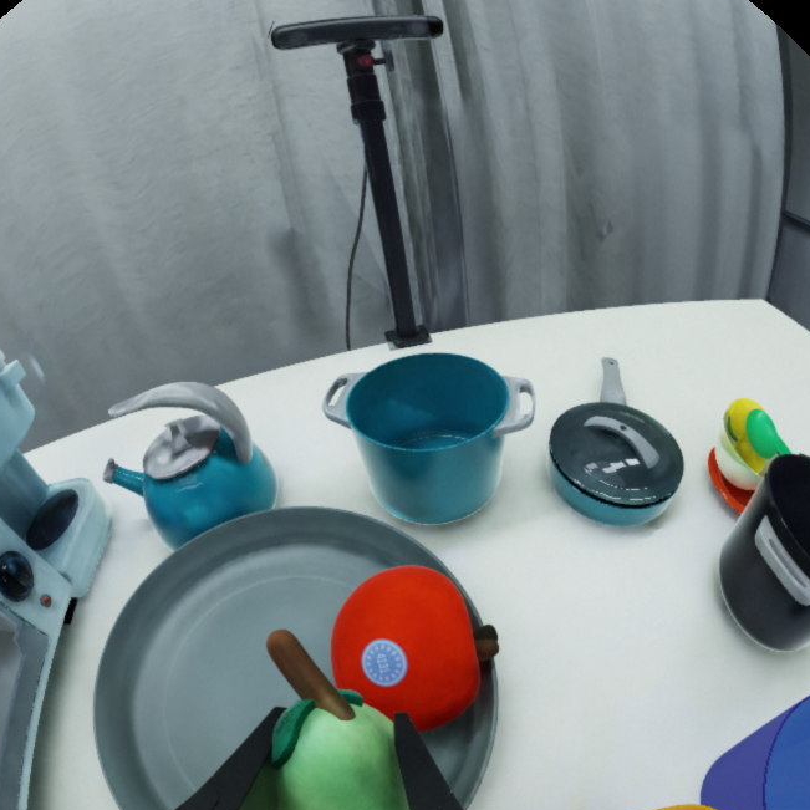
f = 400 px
| the black pot near column 809, row 535 vertical offset from gripper line, end-effector frame | 0.2 cm up |
| the cookware near column 631, row 462 left or right of hand | right |
| gripper lateral delta to the black pot near column 809, row 535 | 33.5 cm right |
| required lateral move for the teal kettle near column 204, row 497 | left |
| end effector lateral offset to the red fruit plushie near column 407, row 662 | 2.4 cm right |
| the teal pot near column 412, row 462 offset from fingertips | 3.1 cm right, 3.9 cm up and 15.0 cm forward |
